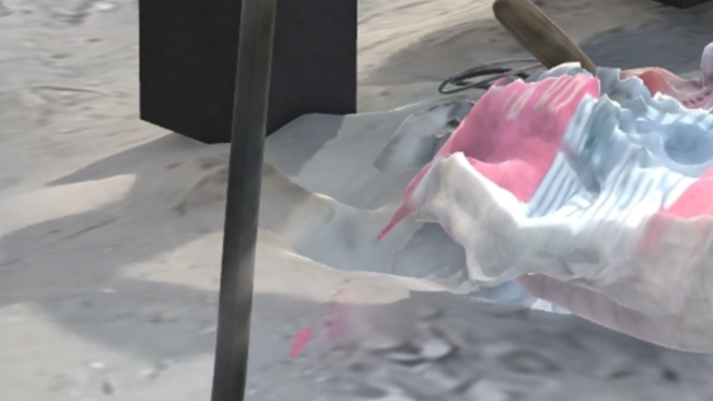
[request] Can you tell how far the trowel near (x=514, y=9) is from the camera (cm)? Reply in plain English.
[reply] It's about 401 centimetres away.
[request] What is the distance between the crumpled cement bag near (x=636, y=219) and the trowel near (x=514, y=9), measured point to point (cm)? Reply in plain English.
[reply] It's about 29 centimetres.
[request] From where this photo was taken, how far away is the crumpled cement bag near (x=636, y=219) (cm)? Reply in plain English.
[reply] 379 centimetres.
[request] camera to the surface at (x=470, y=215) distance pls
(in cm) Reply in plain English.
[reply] Somewhere near 387 centimetres.
